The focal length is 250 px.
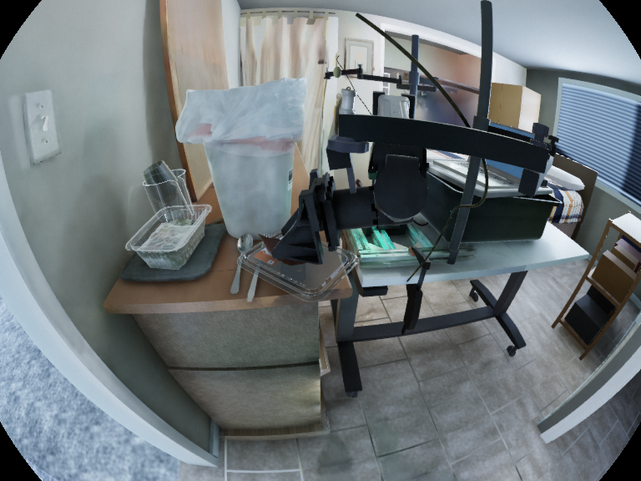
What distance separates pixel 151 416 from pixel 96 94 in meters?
0.748

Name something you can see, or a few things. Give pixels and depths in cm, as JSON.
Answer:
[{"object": "gray mat", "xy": [205, 256], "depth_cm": 47.2}, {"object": "white plastic bin bag", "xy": [273, 127], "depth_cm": 41.7}, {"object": "clear plastic package", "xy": [173, 255], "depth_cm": 41.1}]

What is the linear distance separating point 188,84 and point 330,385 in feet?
4.540

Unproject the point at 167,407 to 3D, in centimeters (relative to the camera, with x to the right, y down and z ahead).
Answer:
(-44.4, 48.3, 53.0)

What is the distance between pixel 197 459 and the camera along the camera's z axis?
1.982 feet

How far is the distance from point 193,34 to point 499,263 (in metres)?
1.366

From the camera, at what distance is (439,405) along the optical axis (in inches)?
37.17

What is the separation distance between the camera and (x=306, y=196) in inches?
11.36

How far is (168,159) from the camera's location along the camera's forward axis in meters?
0.750

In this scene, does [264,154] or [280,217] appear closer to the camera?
[264,154]

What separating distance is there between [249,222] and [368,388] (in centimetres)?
100.2

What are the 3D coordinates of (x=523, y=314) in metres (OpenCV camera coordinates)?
(1.484, 0.539, 1.381)

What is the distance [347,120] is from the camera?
21.3 cm

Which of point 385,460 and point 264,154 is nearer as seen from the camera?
point 264,154

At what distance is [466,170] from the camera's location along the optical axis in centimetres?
81.3

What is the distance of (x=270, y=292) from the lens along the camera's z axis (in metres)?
0.404

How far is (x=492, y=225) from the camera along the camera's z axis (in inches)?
28.66

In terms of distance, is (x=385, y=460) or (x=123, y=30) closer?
(x=123, y=30)
